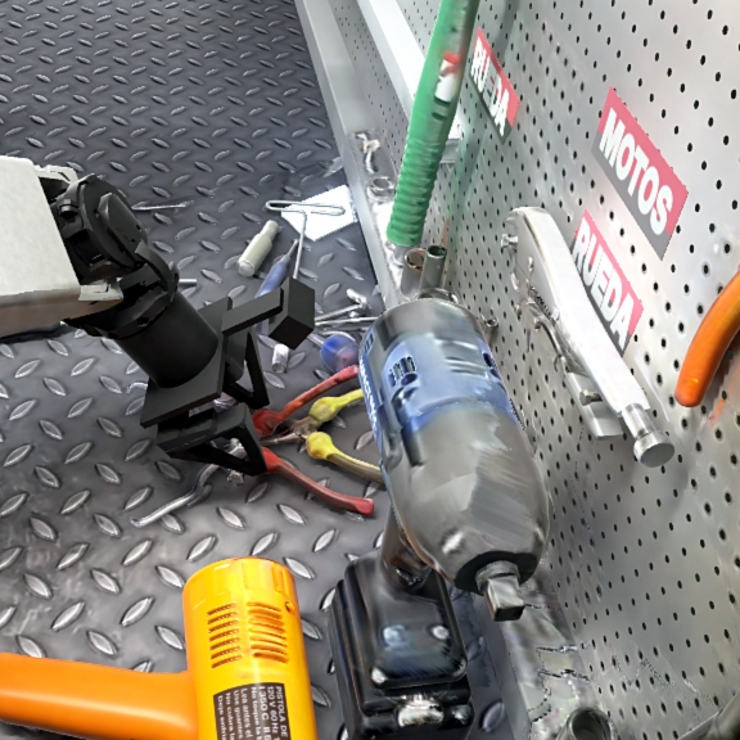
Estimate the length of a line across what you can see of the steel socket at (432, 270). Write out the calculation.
Physical size ≈ 3.7 cm
Edge pixels: (429, 287), (437, 245)
Size in the image = √((437 − 429)² + (287 − 245)²) = 43 px
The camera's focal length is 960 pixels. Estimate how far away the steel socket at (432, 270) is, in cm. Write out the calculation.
Distance = focal length × physical size ÷ size in the image = 960 × 3.7 ÷ 43 = 82.6 cm
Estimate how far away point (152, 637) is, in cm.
65.4
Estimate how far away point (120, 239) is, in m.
0.61
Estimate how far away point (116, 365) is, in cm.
83.4
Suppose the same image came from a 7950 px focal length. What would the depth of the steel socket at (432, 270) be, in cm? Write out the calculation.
Distance = focal length × physical size ÷ size in the image = 7950 × 3.7 ÷ 43 = 684.1 cm
